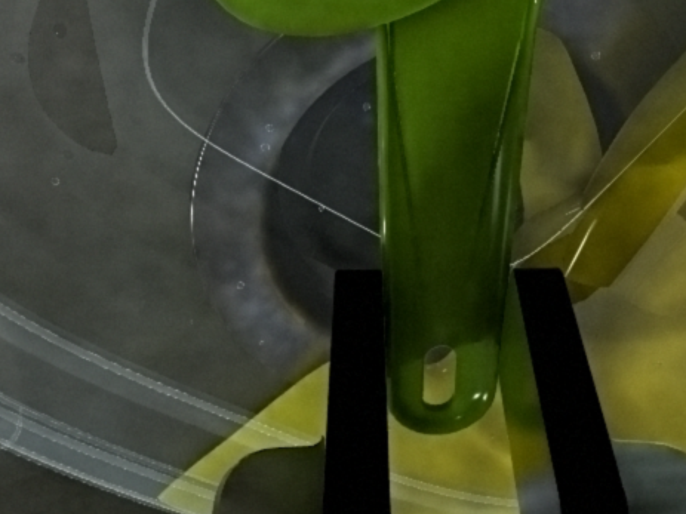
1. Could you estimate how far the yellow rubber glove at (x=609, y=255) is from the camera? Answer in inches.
5.5 in, roughly.
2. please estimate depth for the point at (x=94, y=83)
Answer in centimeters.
That's 12.5 cm.
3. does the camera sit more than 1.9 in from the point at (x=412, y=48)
yes
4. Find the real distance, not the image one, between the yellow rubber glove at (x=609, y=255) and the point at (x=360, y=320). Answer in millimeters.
Roughly 78 mm.
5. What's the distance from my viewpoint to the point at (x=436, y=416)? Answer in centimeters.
Its depth is about 11.1 cm.
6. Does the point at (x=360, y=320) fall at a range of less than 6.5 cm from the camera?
no
